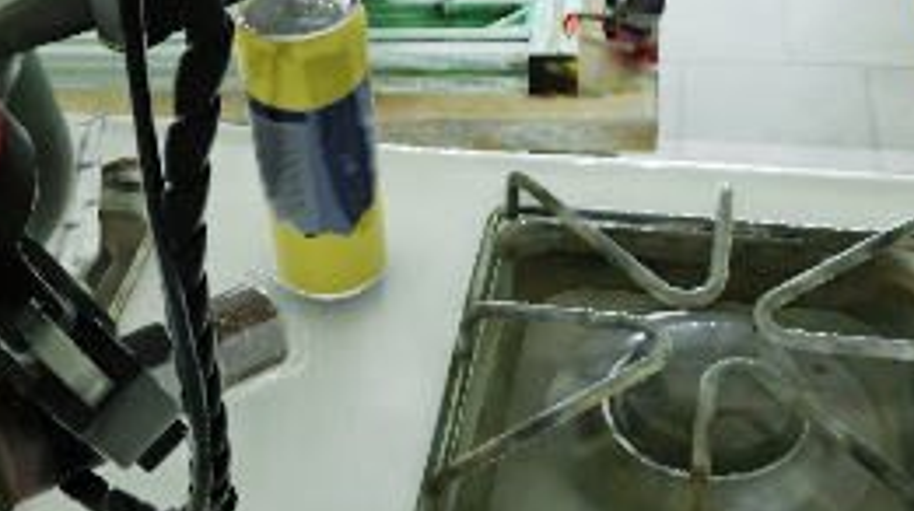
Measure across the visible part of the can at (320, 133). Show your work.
Physical size ≈ 5.6 cm
Edges: (252, 141), (377, 128)
Apparent size = √((377 - 252)² + (141 - 128)²) = 126 px
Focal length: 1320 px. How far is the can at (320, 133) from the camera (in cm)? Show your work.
Depth = focal length × physical size / apparent size = 1320 × 5.6 / 126 = 58.7 cm
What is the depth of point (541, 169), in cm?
69.1
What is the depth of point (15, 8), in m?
0.314
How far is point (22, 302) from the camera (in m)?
0.360
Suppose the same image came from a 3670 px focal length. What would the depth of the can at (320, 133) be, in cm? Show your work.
Depth = focal length × physical size / apparent size = 3670 × 5.6 / 126 = 163.1 cm
